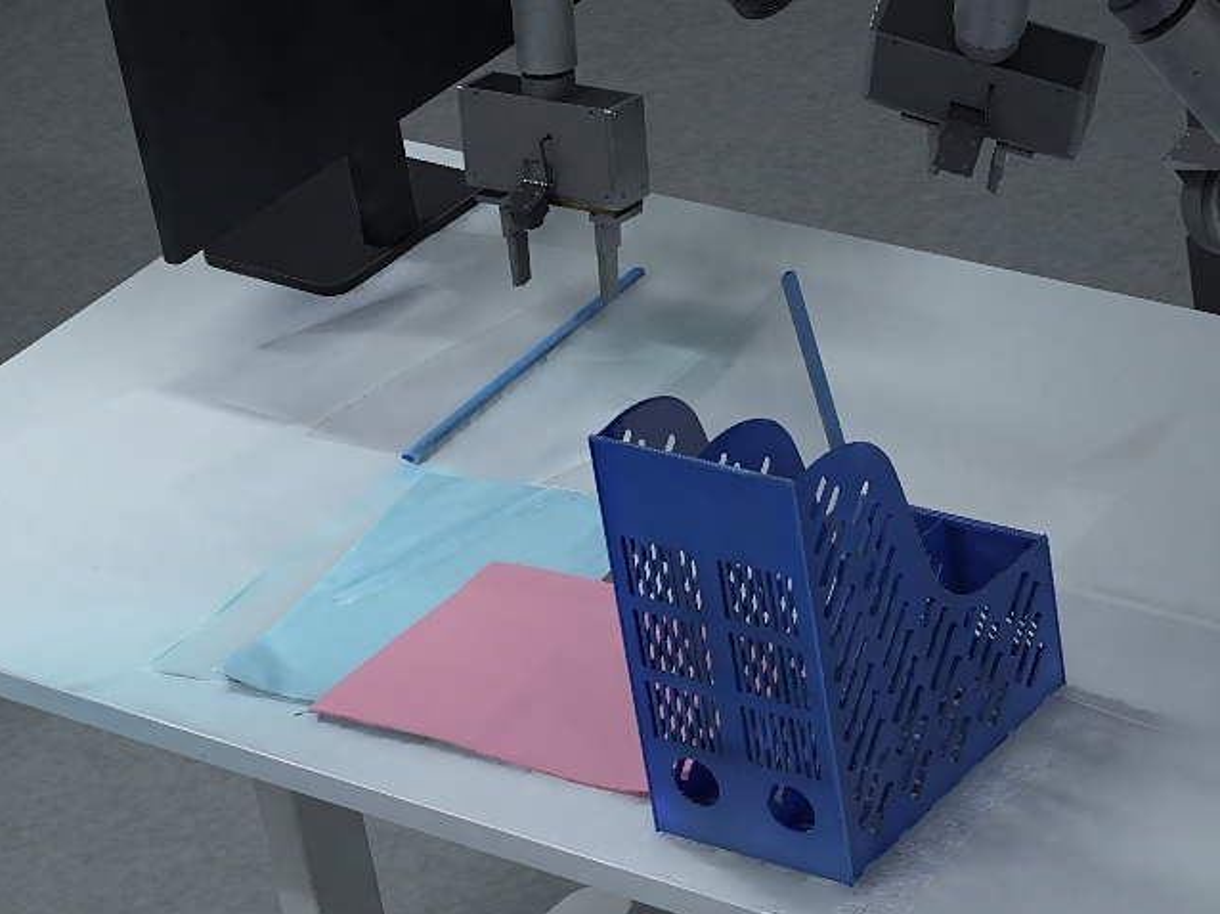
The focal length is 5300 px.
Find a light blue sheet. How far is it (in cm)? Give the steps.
Pixel: (448, 551)
Edges: (267, 630), (590, 493)
Size in the image = sqrt((590 - 267)^2 + (630 - 493)^2) = 351 px
True size: about 27.4 cm
Distance = focal length * true size / size in the image = 5300 * 27.4 / 351 = 413.7 cm
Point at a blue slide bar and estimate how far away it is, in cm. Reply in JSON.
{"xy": [492, 392], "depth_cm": 416.0}
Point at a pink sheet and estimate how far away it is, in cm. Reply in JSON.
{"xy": [515, 645], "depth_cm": 382.7}
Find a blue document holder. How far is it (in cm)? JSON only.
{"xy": [1006, 561], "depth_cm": 364.2}
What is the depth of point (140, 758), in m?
5.246
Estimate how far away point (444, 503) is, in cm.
402.9
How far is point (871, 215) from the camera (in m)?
5.972
